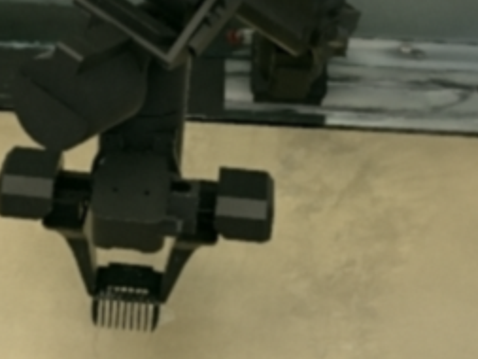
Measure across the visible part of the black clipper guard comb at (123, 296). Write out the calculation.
Physical size ≈ 4.8 cm
Opposite edges: (92, 293), (160, 300)
Size in pixels = √((160 - 92)² + (300 - 293)²) = 68 px
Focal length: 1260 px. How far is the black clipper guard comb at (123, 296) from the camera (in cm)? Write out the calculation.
Distance from the camera = focal length · physical size / size in pixels = 1260 · 4.8 / 68 = 88.9 cm
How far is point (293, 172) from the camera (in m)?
1.051
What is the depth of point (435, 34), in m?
1.115
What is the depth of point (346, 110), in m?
1.089
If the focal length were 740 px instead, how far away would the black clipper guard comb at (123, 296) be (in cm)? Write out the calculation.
Distance from the camera = focal length · physical size / size in pixels = 740 · 4.8 / 68 = 52.2 cm
